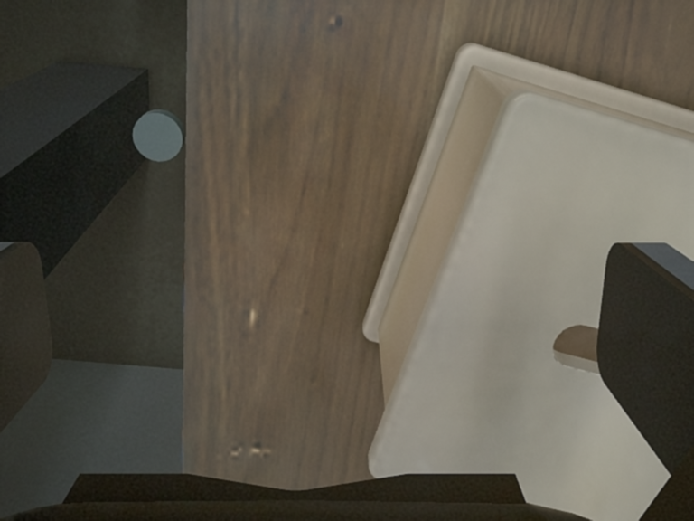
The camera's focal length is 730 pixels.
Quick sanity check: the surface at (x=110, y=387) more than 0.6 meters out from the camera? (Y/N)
Y.
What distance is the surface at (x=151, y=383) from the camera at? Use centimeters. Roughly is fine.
Depth: 135 centimeters.
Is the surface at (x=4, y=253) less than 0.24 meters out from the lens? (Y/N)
Y.
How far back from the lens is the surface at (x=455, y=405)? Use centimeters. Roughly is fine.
It's 26 centimeters away.
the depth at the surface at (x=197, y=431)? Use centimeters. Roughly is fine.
Estimated at 40 centimeters.
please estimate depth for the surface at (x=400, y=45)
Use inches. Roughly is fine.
That's 12 inches.
